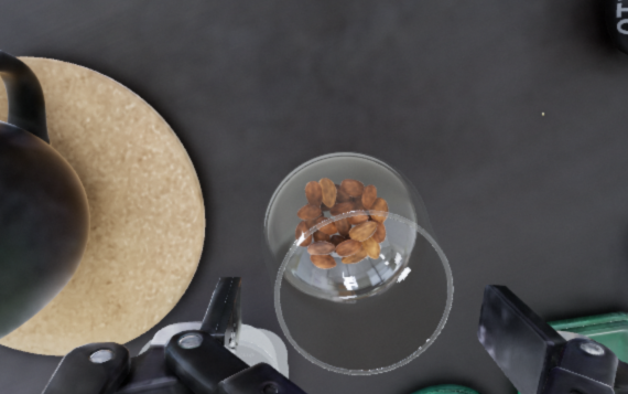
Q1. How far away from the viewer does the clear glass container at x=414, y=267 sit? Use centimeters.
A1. 24.6 cm.

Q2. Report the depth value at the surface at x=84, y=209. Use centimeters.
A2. 22.2 cm.

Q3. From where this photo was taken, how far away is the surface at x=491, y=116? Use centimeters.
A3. 26.4 cm.

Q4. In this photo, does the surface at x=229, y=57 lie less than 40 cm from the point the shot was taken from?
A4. Yes.

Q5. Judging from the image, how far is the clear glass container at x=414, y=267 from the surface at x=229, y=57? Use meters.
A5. 0.157 m.

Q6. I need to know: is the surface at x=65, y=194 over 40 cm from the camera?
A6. No.

